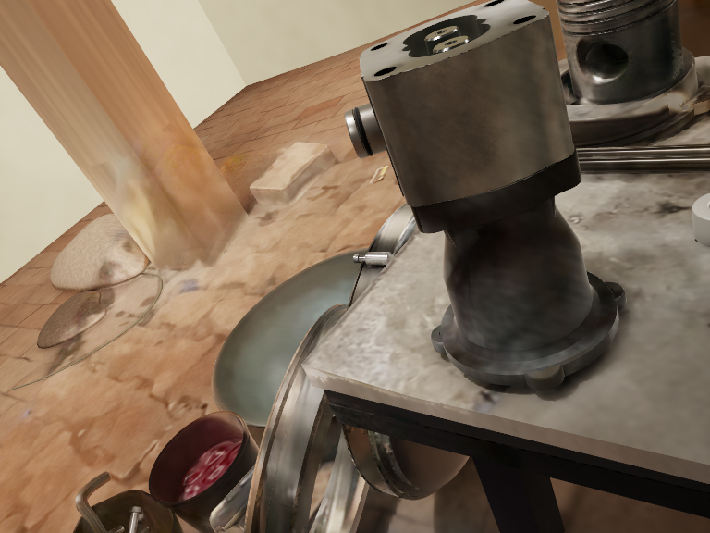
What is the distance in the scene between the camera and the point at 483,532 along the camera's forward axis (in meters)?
0.651

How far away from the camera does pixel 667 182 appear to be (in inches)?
18.73

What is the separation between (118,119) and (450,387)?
131.9 centimetres

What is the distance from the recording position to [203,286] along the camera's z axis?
1.556m

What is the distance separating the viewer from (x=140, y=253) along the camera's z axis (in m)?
1.942

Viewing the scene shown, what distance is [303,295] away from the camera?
1.126 meters

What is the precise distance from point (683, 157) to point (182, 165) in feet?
4.508

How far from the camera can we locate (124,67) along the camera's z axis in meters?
1.508

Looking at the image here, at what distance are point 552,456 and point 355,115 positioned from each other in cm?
22.3

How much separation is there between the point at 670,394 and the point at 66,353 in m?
1.636

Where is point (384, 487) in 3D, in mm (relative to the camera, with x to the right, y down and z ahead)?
(28, 214, 576)

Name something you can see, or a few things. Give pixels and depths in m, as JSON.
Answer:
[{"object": "long metal rod", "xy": [679, 161], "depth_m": 0.476}, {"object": "grey pump housing", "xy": [433, 117], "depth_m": 0.283}]

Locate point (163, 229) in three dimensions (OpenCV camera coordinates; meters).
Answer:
(-0.533, -0.104, 1.649)

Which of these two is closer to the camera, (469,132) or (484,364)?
(469,132)

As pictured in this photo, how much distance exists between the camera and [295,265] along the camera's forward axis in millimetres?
1397

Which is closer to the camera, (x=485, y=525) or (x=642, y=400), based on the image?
(x=642, y=400)

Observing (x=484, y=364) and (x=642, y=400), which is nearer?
(x=642, y=400)

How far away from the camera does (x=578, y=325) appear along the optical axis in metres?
0.342
